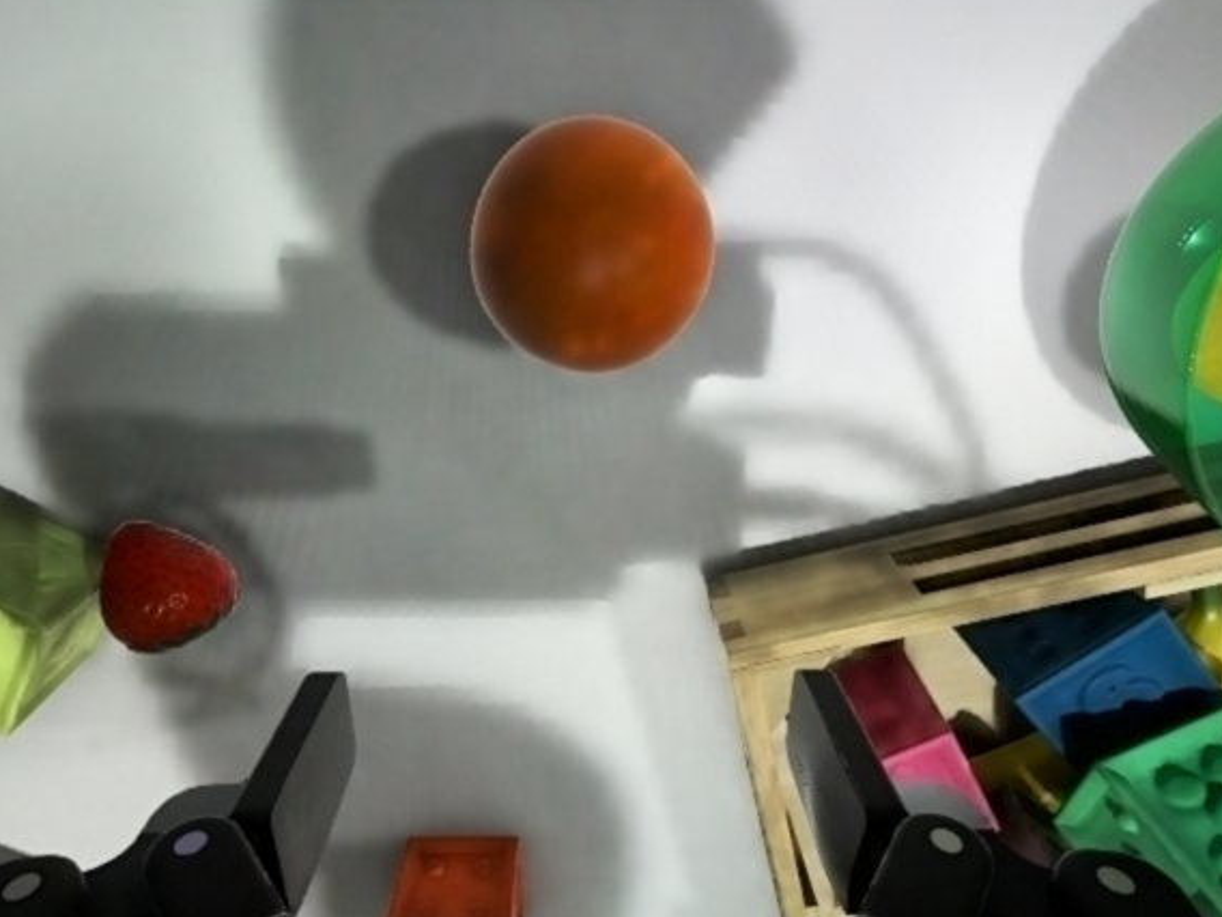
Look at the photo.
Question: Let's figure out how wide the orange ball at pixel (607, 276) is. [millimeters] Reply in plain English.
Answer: The physical width of the orange ball at pixel (607, 276) comes out to 66mm.

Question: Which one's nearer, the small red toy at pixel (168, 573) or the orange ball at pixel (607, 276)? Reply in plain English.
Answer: Weighing the small red toy at pixel (168, 573) against the orange ball at pixel (607, 276) for camera distance, the nearer is the orange ball.

